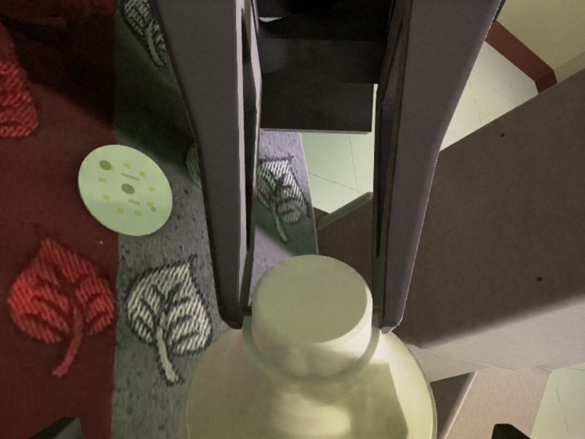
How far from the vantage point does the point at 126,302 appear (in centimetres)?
29.1

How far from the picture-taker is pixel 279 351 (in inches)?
3.90

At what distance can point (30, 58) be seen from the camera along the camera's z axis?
0.316 metres

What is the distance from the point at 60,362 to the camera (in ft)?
0.852

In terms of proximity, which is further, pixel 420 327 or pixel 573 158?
pixel 420 327

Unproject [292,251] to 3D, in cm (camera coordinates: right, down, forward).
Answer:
(0.0, 2.2, 39.5)

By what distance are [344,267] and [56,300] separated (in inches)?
8.02

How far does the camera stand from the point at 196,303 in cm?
32.0

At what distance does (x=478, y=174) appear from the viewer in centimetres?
50.5

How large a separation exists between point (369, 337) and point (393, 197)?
0.026m

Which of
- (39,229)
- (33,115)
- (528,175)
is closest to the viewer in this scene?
(39,229)

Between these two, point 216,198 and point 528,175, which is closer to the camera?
point 216,198

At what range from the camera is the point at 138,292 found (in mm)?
298

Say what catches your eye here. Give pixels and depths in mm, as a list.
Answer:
- pale green disc [123, 185]: 318 mm

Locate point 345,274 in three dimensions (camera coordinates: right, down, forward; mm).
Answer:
(10, 10, 107)

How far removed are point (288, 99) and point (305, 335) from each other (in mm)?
133

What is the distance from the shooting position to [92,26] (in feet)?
1.159

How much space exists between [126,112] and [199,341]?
0.472 feet
